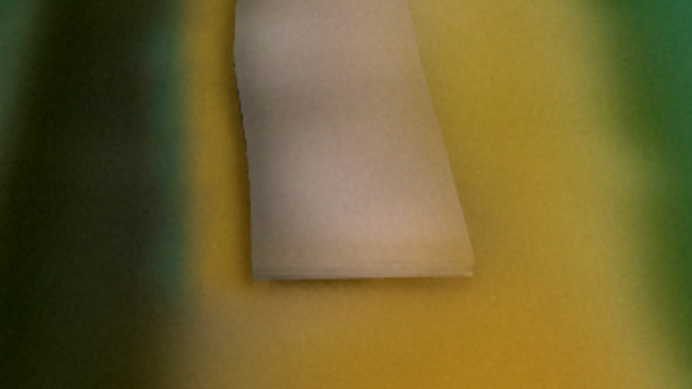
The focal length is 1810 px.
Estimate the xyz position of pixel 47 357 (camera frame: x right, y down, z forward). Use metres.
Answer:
(-0.030, 0.016, 0.185)

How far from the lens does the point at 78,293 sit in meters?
0.192

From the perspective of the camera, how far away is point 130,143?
0.211 m

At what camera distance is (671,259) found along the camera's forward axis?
19.7cm

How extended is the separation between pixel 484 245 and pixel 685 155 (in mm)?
29

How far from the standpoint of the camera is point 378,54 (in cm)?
21.9

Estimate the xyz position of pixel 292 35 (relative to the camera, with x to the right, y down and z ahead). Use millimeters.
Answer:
(-7, -19, 221)

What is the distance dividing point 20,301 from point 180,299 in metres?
0.017

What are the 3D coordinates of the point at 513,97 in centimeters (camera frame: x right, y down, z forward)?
(2.0, -1.2, 21.8)

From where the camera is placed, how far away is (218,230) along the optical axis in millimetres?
200

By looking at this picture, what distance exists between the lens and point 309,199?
0.198 metres

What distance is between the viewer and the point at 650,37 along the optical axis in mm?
228

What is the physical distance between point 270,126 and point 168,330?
3.1 centimetres

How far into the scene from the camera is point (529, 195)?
20.5cm

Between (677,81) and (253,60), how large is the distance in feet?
0.170

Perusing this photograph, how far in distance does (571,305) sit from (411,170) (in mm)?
24

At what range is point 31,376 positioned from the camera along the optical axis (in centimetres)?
18.3
